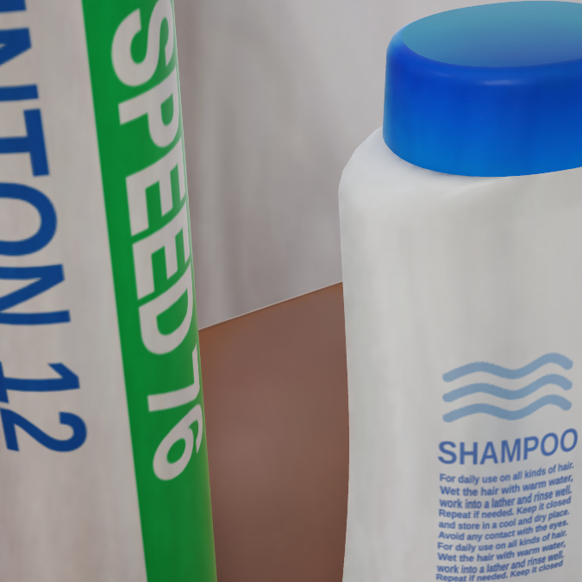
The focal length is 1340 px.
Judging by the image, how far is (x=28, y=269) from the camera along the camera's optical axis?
0.976 ft

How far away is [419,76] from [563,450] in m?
0.091

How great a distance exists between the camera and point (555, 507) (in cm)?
30.5

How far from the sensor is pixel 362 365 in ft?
0.984

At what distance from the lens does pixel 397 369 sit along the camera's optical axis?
0.950 feet

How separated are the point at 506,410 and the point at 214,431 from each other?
228mm

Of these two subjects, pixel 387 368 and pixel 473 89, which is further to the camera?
pixel 387 368

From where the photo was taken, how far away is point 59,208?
0.955ft

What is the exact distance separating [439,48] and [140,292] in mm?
91

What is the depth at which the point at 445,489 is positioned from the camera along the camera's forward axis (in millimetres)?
299

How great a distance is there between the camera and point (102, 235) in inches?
11.75

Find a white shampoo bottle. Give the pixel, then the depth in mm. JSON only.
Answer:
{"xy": [492, 537], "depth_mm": 305}

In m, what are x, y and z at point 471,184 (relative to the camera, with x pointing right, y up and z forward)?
(0.036, 0.021, 0.269)

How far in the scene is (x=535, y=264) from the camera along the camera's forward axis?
27.8 cm

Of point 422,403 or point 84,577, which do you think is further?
point 84,577

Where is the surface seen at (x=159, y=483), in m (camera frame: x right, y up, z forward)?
(-0.034, -0.049, 0.341)

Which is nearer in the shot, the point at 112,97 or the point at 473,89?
the point at 473,89

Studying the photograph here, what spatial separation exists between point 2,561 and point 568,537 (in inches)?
5.79
